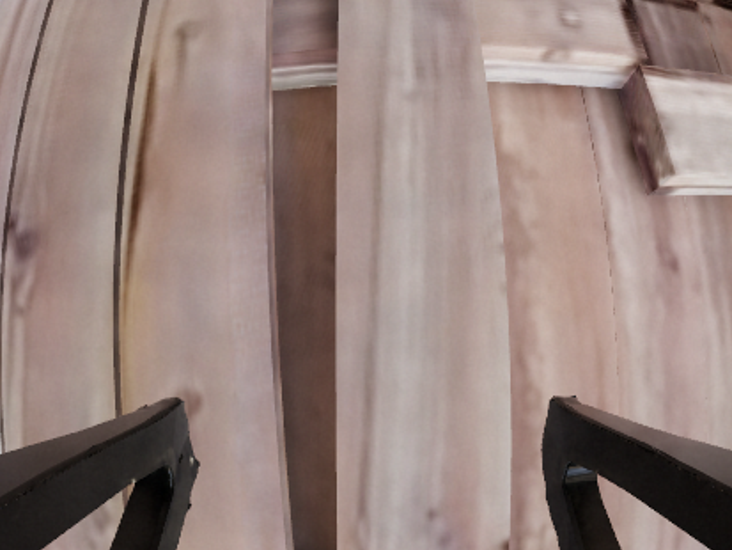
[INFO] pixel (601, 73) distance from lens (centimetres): 23.3
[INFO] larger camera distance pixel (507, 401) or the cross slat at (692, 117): cross slat at (692, 117)
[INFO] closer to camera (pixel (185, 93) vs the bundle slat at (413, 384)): bundle slat at (413, 384)
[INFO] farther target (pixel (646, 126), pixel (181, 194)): pixel (646, 126)
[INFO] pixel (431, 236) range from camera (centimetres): 17.1
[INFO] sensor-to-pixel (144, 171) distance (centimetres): 17.8
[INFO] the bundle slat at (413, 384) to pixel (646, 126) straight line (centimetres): 17.4
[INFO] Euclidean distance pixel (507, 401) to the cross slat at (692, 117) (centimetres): 17.2
